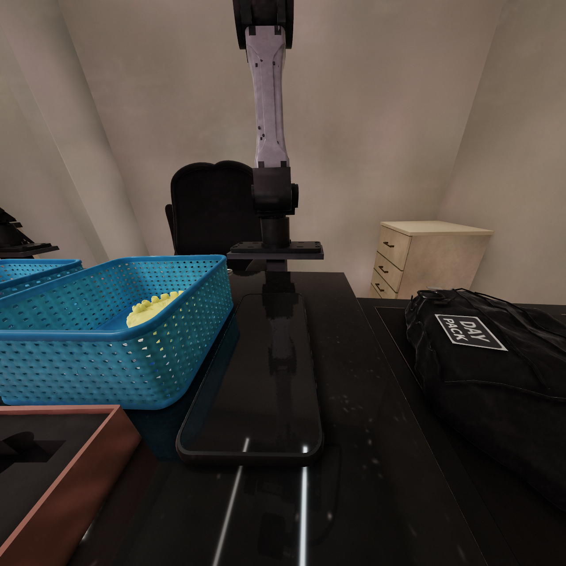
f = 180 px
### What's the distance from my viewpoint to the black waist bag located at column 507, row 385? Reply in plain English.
Depth: 130mm.

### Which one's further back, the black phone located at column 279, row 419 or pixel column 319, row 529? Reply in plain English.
The black phone located at column 279, row 419 lies farther out.

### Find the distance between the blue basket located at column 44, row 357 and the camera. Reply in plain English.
Roughly 95mm from the viewpoint.

